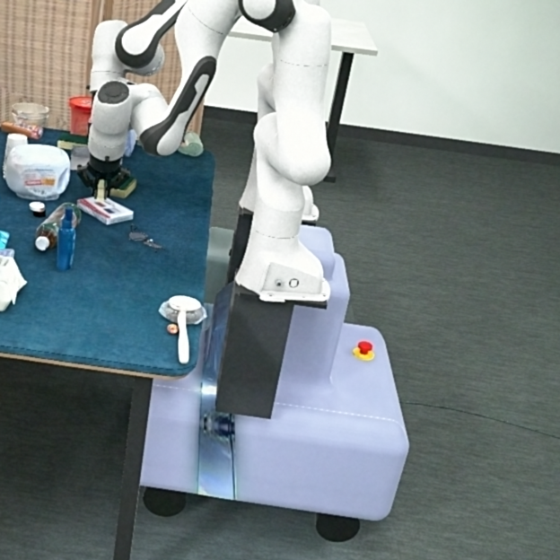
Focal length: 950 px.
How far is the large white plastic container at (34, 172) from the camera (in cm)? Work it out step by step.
Physical span: about 17.0 cm
Edges: (5, 172), (69, 172)
Span in the image = 69 - 5 = 64 px
Distance from the camera = focal length * physical span / span in the image = 950 * 17.0 / 64 = 252.3 cm
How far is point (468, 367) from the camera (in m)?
3.596
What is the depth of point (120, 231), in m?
2.449
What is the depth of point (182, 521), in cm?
264.6
